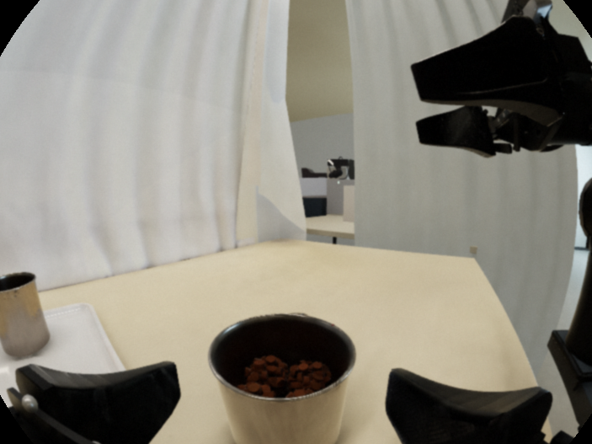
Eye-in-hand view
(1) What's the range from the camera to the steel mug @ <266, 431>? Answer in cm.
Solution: Approximately 8.6 centimetres.
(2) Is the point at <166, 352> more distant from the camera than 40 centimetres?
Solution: no
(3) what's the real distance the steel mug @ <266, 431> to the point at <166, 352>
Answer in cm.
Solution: Best guess: 17.6 centimetres.
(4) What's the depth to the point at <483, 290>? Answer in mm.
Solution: The camera is 339 millimetres from the point at <483, 290>.
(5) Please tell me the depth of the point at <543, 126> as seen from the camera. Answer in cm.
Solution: It's roughly 7.9 centimetres from the lens.
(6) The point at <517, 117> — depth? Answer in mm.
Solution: Its depth is about 102 millimetres.
